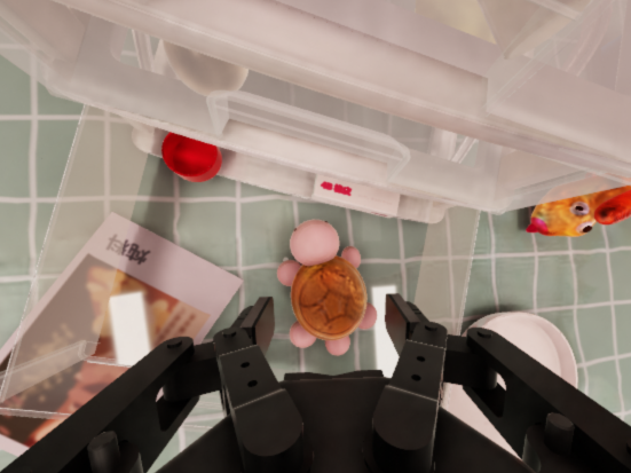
est. distance the spot at pixel (518, 419) to the turtle toy located at (321, 305)	9 centimetres.
3D dist the spot at pixel (481, 318) to the spot at pixel (164, 357)	21 centimetres.
the turtle toy located at (321, 305)/the spot at pixel (0, 164) farther from lens	The spot at pixel (0, 164).
distance between the spot at pixel (196, 363) and the spot at pixel (228, 141)	9 centimetres.
front-most of the spot at pixel (518, 419), the spot at pixel (196, 363)	The spot at pixel (518, 419).
estimated depth of the spot at pixel (164, 357)	9 centimetres.
nearer of the spot at pixel (481, 318) and the spot at pixel (228, 141)	The spot at pixel (228, 141).
distance camera to the spot at pixel (560, 217)	18 centimetres.
